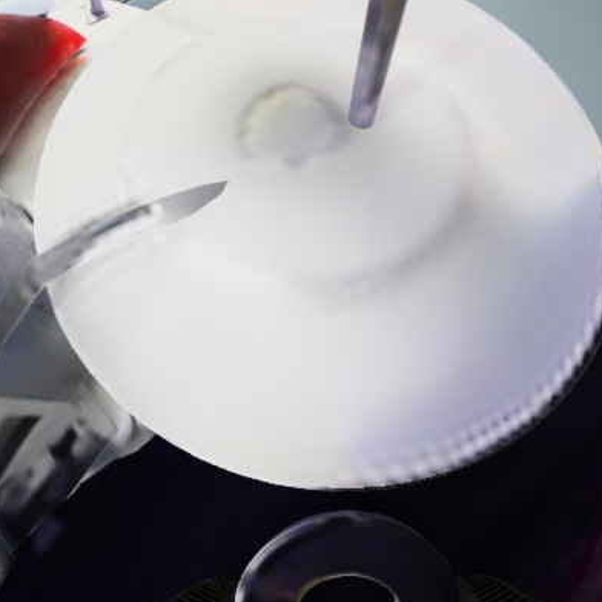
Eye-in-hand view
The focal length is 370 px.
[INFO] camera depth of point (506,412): 3.1 in.
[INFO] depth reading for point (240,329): 3.2 in.
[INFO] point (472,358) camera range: 3.2 in.
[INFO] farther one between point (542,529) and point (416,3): Point (542,529).
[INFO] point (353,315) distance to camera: 3.3 in.
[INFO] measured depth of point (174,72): 3.8 in.
